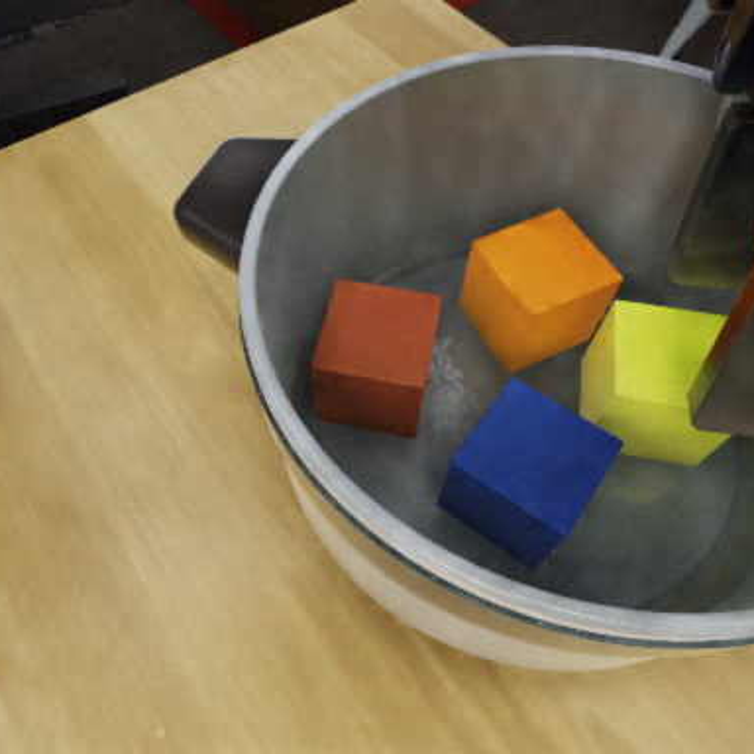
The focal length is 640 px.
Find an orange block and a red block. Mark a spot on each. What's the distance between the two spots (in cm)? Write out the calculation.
Orange block: pixel (564, 295), depth ≈ 14.5 cm
Red block: pixel (354, 379), depth ≈ 13.8 cm
Difference across the image ≈ 5.2 cm
Depth difference = 14.5 − 13.8 = 0.7 cm
Straight-line distance = √(difference across the image² + depth difference²) = √(5.2² + 0.7²) = 5.2 cm
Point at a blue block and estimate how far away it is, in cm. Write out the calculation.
Pixel: (542, 456)
Edges: (485, 537), (564, 406)
Size in pixels = √((564 − 485)² + (537 − 406)²) = 153 px
Physical size ≈ 3.3 cm
Depth = focal length × physical size ÷ size in pixels = 640 × 3.3 ÷ 153 = 13.8 cm
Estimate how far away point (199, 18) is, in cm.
158.1
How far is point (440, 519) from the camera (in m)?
0.15
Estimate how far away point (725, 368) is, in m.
0.10
